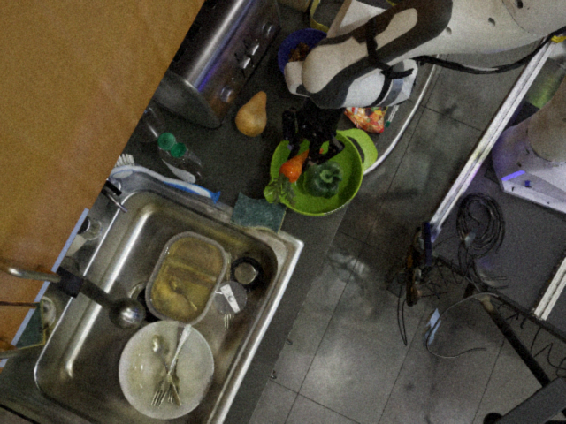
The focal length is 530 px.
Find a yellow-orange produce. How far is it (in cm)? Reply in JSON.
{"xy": [250, 124], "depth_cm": 111.9}
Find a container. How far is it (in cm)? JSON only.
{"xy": [179, 293], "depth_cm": 120.5}
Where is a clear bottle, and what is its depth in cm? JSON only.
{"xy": [190, 162], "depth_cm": 101.9}
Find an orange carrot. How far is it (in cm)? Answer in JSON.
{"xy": [291, 165], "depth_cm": 100.5}
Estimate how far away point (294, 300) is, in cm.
110.8
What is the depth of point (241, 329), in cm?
121.7
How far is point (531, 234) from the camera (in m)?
1.10
